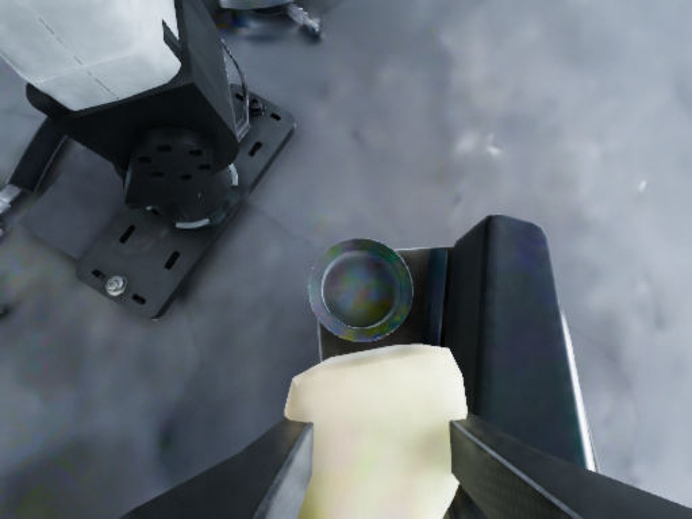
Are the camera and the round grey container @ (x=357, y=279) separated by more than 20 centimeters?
no
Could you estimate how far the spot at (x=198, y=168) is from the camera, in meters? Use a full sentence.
The range from the camera to the spot at (x=198, y=168) is 0.182 meters.
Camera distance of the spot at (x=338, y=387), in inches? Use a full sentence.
From the lens, the spot at (x=338, y=387) is about 2.8 inches away.
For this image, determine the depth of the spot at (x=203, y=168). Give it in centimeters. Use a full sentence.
The spot at (x=203, y=168) sits 18.5 centimeters from the camera.
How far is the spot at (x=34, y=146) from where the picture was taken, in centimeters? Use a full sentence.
In camera coordinates, the spot at (x=34, y=146) has a depth of 27.9 centimeters.
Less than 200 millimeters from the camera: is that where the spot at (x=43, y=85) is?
yes
